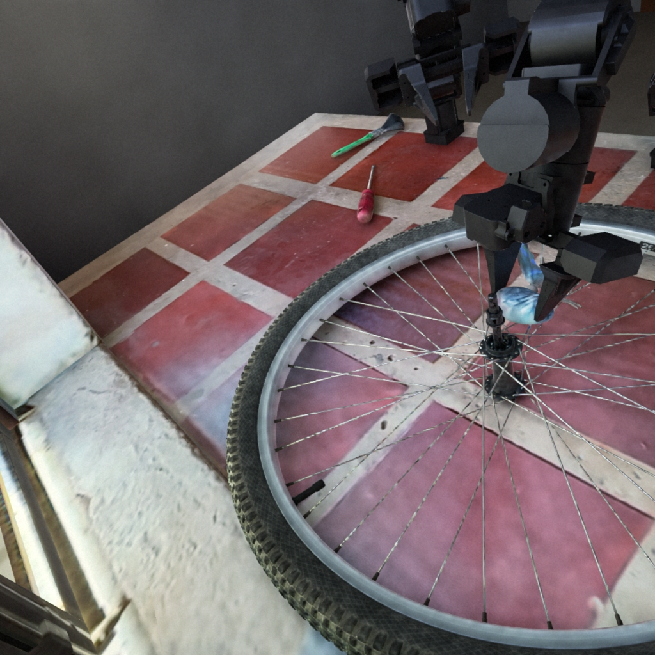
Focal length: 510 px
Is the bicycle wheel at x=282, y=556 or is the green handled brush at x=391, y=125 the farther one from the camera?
Between the bicycle wheel at x=282, y=556 and the green handled brush at x=391, y=125, the more distant from the lens is the green handled brush.
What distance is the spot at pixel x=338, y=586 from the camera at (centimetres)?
The range from the camera to the spot at pixel x=338, y=586 is 41.7 cm.
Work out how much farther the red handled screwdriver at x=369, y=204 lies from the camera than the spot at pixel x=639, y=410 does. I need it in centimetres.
The red handled screwdriver at x=369, y=204 sits deeper in the scene than the spot at pixel x=639, y=410, by 44.3 cm.
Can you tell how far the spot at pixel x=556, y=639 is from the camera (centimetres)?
From where the picture was taken, the spot at pixel x=556, y=639 is about 35.4 cm away.
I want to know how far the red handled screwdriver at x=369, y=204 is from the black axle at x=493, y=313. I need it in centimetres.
Going straight from the red handled screwdriver at x=369, y=204 to the black axle at x=493, y=313 covers 51.0 cm.
